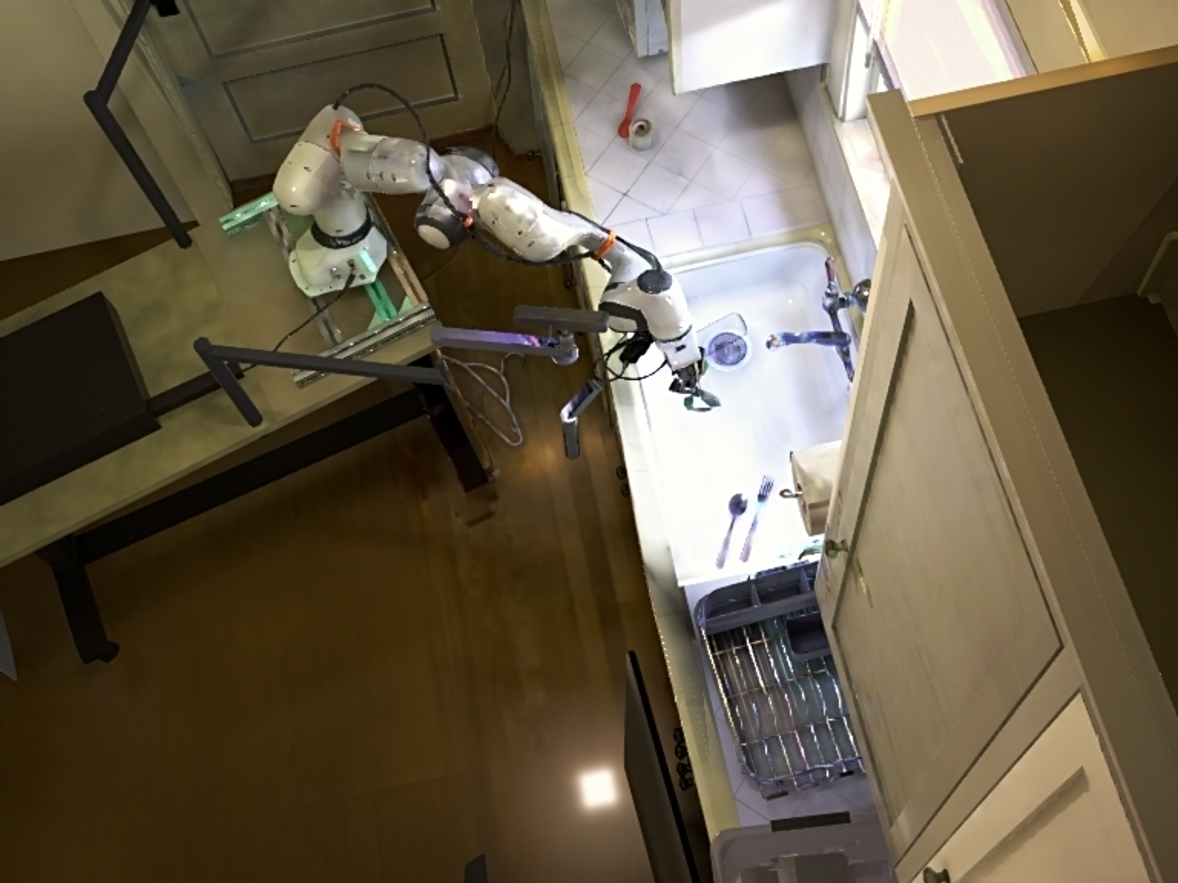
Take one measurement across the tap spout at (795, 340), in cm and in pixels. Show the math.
Physical size ≈ 17.8 cm
Endpoints: (765, 343), (851, 336)
Size in pixels = √((851 − 765)² + (343 − 336)²) = 86 px
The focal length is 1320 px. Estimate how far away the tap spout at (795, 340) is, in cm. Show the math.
Distance = focal length × physical size ÷ size in pixels = 1320 × 17.8 ÷ 86 = 273.2 cm
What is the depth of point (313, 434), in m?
3.666
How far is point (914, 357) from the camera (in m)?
1.301
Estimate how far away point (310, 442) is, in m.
3.656
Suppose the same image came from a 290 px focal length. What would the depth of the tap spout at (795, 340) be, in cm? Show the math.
Distance = focal length × physical size ÷ size in pixels = 290 × 17.8 ÷ 86 = 60.0 cm
